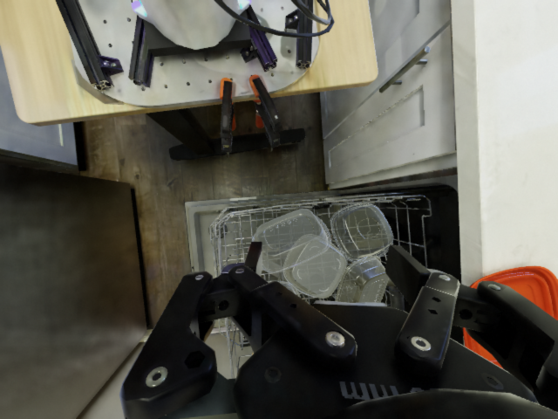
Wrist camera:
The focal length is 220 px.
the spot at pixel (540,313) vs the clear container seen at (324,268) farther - The clear container seen at (324,268)
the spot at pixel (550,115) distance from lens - 34.5 cm
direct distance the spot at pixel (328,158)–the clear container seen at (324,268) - 61.4 cm
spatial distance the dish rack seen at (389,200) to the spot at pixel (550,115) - 29.8 cm
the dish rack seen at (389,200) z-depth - 58.2 cm
